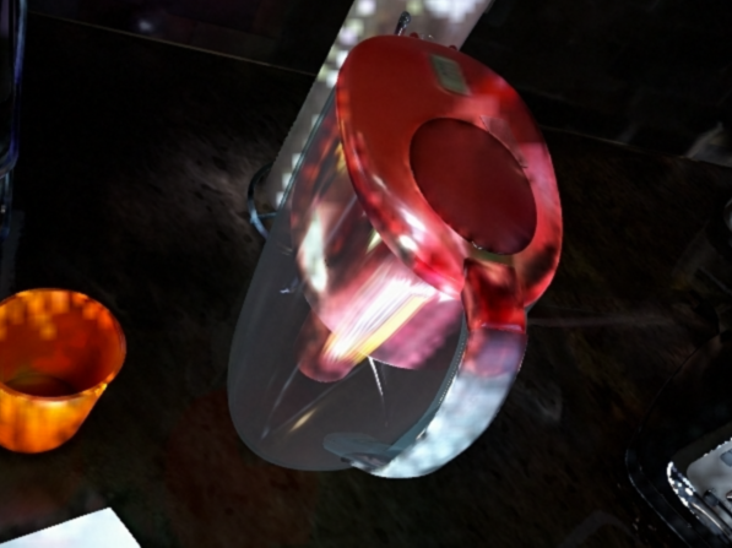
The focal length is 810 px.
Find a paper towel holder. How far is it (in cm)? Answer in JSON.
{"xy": [250, 200], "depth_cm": 70.2}
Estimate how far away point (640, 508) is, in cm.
70.6
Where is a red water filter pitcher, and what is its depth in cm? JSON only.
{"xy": [388, 370], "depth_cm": 45.3}
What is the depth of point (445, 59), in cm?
50.4
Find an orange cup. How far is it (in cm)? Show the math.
Pixel: (63, 364)
Edge pixels: (58, 288), (58, 446)
Span in the image = 446 - 288 = 158 px
Real span ≈ 10.0 cm
Depth = focal length · real span / span in the image = 810 · 10.0 / 158 = 51.3 cm
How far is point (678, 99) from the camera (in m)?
1.058
